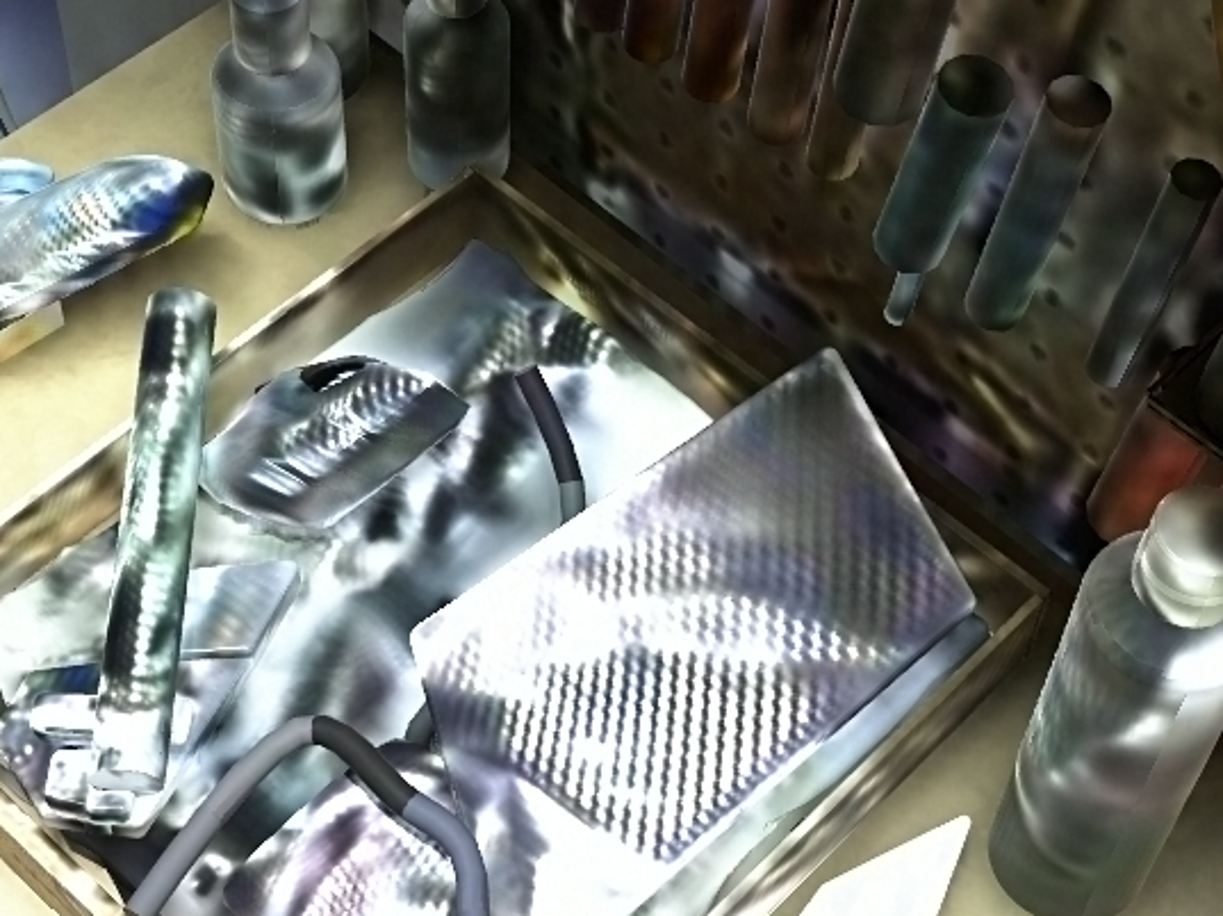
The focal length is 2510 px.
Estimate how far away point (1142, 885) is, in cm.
73.7
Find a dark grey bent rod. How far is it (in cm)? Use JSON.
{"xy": [146, 912], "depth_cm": 67.9}
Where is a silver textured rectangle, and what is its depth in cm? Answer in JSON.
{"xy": [754, 645], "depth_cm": 72.2}
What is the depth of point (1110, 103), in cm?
65.4
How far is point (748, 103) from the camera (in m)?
0.790
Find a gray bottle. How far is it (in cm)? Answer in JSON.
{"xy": [1135, 709], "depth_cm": 63.5}
